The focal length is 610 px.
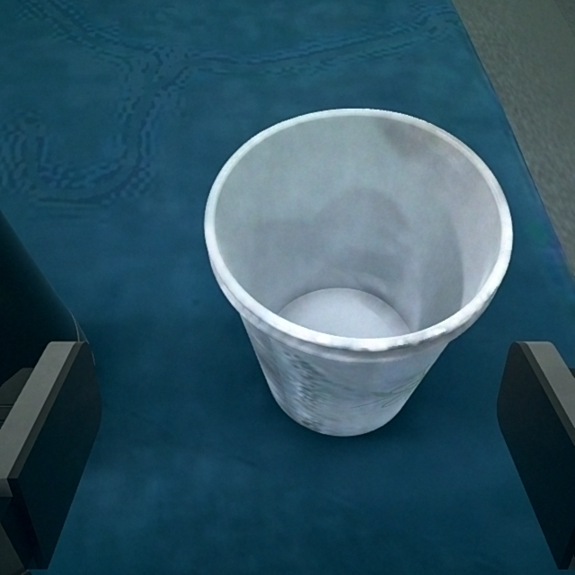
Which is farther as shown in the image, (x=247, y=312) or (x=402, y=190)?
(x=402, y=190)

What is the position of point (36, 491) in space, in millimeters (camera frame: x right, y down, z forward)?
(-40, 33, 98)

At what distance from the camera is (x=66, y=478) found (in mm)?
111

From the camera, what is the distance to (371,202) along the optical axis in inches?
7.56

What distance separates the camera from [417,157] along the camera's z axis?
0.564 feet

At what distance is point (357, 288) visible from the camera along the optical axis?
8.93 inches

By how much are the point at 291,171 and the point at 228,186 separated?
0.087 feet

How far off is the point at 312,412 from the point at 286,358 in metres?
0.04

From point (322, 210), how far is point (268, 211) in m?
0.02

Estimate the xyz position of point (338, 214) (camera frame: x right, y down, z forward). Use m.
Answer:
(0.016, -0.024, 0.198)

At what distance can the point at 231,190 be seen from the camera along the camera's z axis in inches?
6.34

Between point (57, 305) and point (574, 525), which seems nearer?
point (574, 525)

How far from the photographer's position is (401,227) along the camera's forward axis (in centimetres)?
19.4

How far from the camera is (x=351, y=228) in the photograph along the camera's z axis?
7.98 inches

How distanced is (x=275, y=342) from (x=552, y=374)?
0.211 feet

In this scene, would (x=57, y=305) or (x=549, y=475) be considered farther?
(x=57, y=305)

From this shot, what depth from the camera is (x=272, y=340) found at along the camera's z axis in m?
0.15
